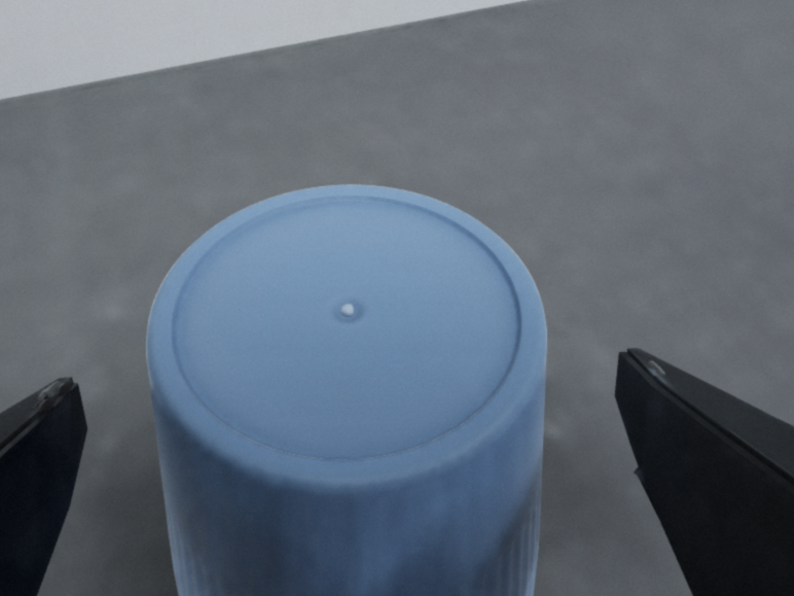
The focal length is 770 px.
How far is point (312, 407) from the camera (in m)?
0.10
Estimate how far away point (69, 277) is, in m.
0.32
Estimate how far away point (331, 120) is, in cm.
39.4
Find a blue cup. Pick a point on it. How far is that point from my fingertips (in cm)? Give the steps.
Where the fingertips would meet: at (357, 393), depth ≈ 12.9 cm
Blue cup: at (350, 385), depth ≈ 10.1 cm
Forward = object depth − fingertip depth = 10.1 − 12.9 = -2.8 cm
Right of the fingertips ≈ 0.0 cm
Down from the fingertips ≈ -0.5 cm
Distance = √(forward² + right² + down²) = √((-2.8)² + 0.0² + (-0.5)²) = 2.8 cm
